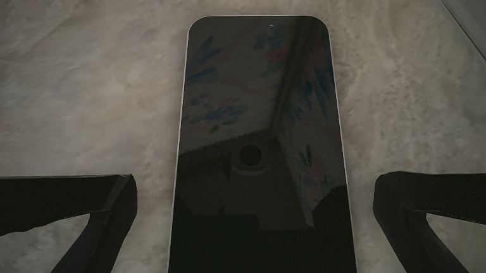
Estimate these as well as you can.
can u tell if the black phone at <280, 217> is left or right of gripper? Confirmed: right.
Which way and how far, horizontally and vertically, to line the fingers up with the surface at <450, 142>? It needs 95 millimeters to the right and 10 millimeters up.
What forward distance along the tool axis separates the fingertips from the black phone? Estimated 9 millimeters.
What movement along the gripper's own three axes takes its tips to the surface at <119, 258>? Head 55 millimeters to the left, 34 millimeters down and 9 millimeters forward.
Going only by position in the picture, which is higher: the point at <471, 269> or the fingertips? In the picture, the fingertips appear higher than the point at <471, 269>.
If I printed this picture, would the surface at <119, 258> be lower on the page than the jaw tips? Yes.
